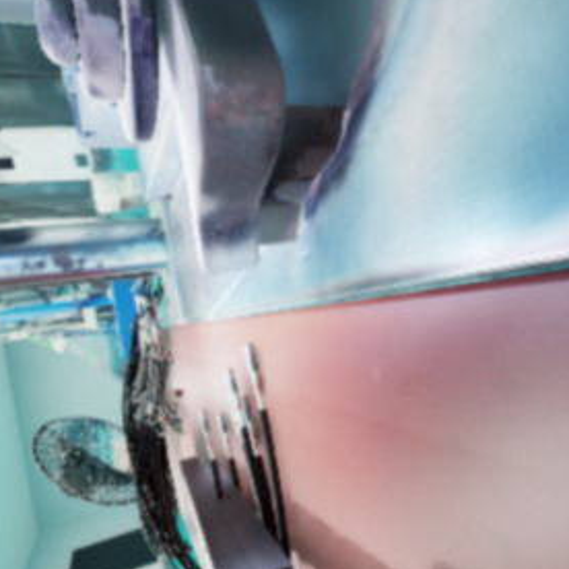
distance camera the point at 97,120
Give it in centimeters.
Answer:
24.8
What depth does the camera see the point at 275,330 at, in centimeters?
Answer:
13.9
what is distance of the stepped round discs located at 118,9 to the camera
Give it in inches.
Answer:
3.6
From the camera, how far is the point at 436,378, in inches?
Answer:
2.7
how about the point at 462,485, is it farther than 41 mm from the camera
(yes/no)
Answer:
Yes
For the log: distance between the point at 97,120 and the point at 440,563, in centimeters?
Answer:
25.0
